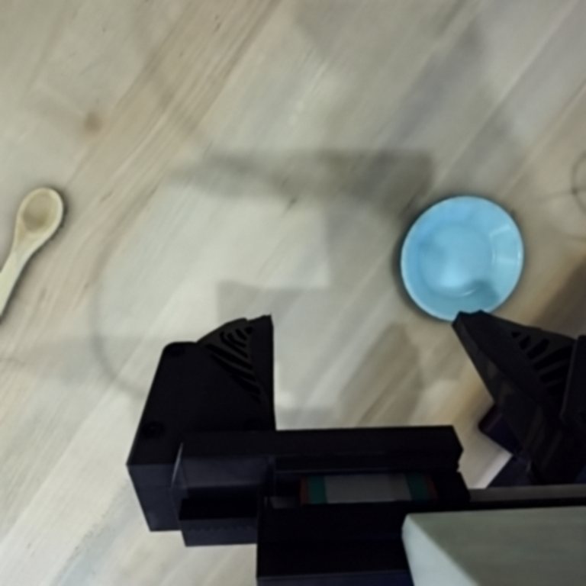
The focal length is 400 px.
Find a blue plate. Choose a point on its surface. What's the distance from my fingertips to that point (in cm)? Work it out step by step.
Where the fingertips would meet: pixel (364, 311), depth ≈ 20.3 cm
Blue plate: pixel (472, 237), depth ≈ 26.1 cm
Forward = object depth − fingertip depth = 26.1 − 20.3 = 5.8 cm
Right of the fingertips ≈ 8.1 cm
Down from the fingertips ≈ -4.5 cm
Distance = √(forward² + right² + down²) = √(5.8² + 8.1² + (-4.5)²) = 10.9 cm
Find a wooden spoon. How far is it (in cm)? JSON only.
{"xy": [44, 218], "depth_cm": 24.7}
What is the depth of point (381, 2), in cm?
24.0
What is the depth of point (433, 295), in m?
0.263
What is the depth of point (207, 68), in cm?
24.1
